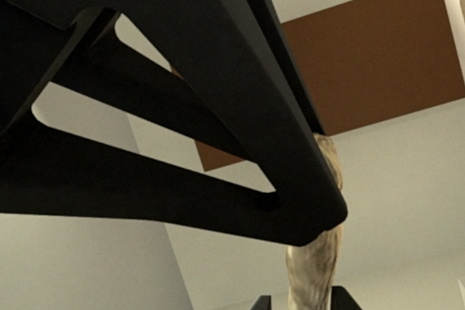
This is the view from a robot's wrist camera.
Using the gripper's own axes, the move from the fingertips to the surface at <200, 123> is 3 centimeters left, 4 centimeters up and 2 centimeters forward.
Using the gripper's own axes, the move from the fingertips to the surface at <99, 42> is 5 centimeters left, 6 centimeters up and 2 centimeters forward.
